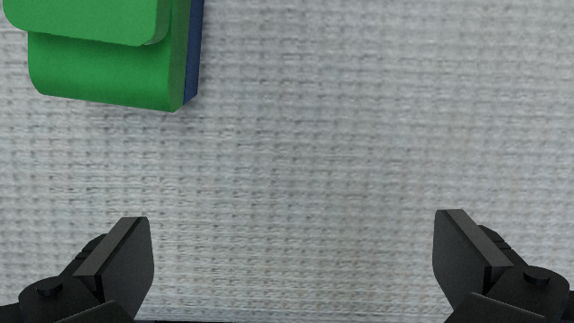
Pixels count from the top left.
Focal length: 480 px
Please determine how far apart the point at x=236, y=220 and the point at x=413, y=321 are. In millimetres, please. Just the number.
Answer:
144
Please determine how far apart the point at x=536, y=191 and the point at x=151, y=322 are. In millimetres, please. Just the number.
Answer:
1063
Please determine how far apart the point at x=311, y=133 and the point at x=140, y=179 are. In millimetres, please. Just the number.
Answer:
113
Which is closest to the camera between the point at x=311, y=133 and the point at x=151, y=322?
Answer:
point at x=311, y=133
